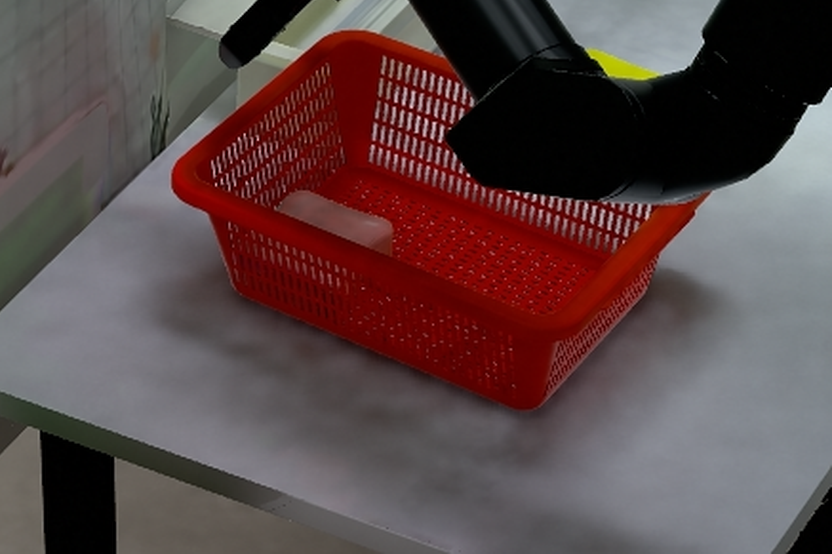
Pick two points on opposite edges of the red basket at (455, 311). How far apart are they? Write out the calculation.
Real size ≈ 31.9 cm
Opposite edges: (226, 118), (622, 315)
Size in pixels = √((622 − 226)² + (315 − 118)²) = 442 px
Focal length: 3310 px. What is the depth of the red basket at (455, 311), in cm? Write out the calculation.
Distance = focal length × real size ÷ size in pixels = 3310 × 31.9 ÷ 442 = 238.9 cm
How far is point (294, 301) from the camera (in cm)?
237.2
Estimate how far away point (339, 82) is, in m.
2.496
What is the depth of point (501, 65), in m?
2.081
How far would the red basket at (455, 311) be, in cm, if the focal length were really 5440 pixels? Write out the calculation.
Distance = focal length × real size ÷ size in pixels = 5440 × 31.9 ÷ 442 = 392.6 cm
